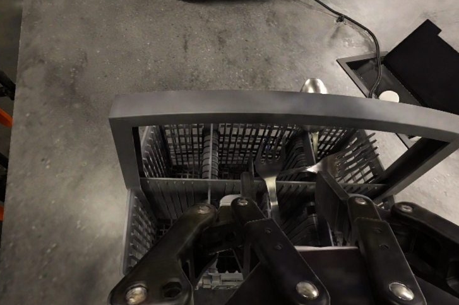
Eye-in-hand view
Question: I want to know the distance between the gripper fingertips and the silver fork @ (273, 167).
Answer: 4 cm

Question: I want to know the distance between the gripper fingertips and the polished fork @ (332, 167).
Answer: 8 cm

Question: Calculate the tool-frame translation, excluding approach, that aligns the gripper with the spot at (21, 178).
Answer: left 29 cm; down 6 cm

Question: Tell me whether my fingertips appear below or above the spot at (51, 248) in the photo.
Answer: above

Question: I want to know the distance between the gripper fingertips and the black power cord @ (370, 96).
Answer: 37 cm

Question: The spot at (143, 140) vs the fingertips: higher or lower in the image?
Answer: higher

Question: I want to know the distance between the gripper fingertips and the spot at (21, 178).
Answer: 33 cm

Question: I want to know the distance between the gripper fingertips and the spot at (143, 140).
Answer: 13 cm

